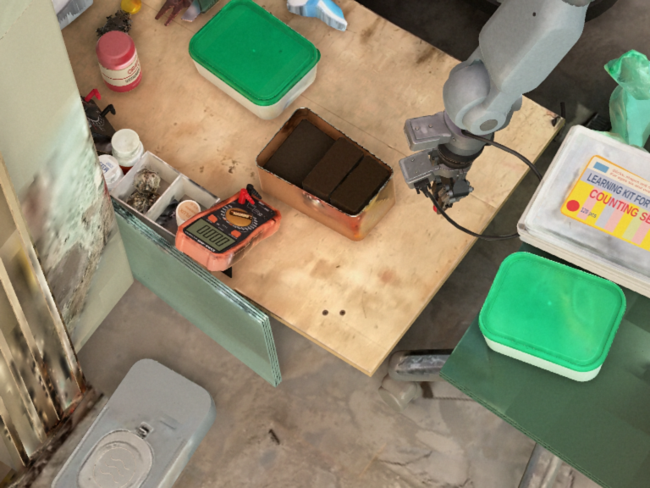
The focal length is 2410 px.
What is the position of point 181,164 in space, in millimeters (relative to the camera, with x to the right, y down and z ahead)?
(-223, -123, 3751)

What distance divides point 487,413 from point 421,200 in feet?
1.119

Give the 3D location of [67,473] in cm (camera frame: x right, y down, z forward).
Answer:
(-38.8, 34.5, 363.1)

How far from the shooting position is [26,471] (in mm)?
3681

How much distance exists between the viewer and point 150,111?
12.467 feet

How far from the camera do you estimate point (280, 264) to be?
365.9cm

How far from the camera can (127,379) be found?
3697mm

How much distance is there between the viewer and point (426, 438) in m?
3.664

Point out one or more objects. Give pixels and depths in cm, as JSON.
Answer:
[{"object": "orange digital multimeter", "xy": [204, 233], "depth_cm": 356.5}, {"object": "green lidded tub", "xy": [297, 89], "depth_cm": 376.1}]

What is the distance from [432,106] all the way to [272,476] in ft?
2.067

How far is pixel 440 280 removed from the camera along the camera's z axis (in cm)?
362.9

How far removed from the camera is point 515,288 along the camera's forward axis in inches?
128.44

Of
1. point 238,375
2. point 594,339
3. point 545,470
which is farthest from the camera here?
point 238,375

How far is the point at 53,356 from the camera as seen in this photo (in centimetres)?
358.8

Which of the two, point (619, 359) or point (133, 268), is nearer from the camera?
point (619, 359)

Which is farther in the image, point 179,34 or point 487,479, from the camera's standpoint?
point 179,34

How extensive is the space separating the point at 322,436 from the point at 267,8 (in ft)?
2.316

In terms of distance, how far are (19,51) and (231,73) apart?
0.690 m
